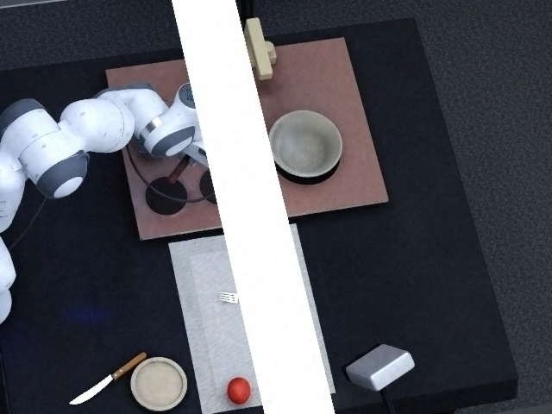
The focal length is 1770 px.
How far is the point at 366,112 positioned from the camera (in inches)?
174.46

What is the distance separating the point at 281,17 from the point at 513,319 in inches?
46.64

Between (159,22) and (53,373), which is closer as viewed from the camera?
(53,373)

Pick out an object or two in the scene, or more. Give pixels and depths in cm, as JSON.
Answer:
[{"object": "bowl", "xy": [304, 147], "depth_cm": 435.9}, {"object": "red tomato", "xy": [235, 392], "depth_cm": 402.1}, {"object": "knife", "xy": [90, 392], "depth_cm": 402.6}, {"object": "brown sausage", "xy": [172, 175], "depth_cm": 411.4}, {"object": "beige round plate", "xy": [158, 385], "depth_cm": 404.9}]

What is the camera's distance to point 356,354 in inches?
163.30

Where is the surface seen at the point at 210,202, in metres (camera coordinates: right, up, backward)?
(-0.157, 0.011, -4.227)

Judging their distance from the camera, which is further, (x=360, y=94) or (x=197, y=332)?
(x=360, y=94)

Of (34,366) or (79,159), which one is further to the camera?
(34,366)

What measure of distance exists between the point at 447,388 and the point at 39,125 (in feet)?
3.948

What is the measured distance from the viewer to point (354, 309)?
419.6 centimetres

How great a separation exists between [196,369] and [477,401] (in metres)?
0.677

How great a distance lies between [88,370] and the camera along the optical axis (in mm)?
4054

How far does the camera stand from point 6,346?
159.69 inches

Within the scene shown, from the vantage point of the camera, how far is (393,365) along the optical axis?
351.1cm

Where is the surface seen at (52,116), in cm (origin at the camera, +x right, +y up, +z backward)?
(-54.5, 22.2, -432.5)

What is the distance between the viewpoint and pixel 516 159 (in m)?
5.367

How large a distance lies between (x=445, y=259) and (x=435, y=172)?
0.233 m

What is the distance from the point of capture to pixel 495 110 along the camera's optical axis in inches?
213.89
